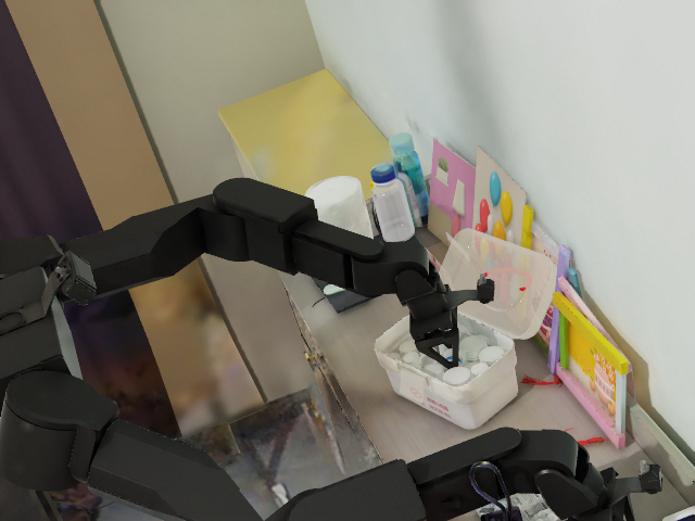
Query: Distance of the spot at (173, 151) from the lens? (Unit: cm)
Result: 345
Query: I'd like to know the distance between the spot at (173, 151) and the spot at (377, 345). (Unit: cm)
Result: 146
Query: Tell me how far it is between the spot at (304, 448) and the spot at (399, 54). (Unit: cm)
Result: 142
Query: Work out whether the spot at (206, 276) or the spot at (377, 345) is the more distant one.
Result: spot at (206, 276)
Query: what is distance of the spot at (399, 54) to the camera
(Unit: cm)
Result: 261
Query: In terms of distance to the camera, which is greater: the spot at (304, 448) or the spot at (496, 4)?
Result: spot at (304, 448)
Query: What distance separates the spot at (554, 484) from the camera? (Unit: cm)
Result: 167
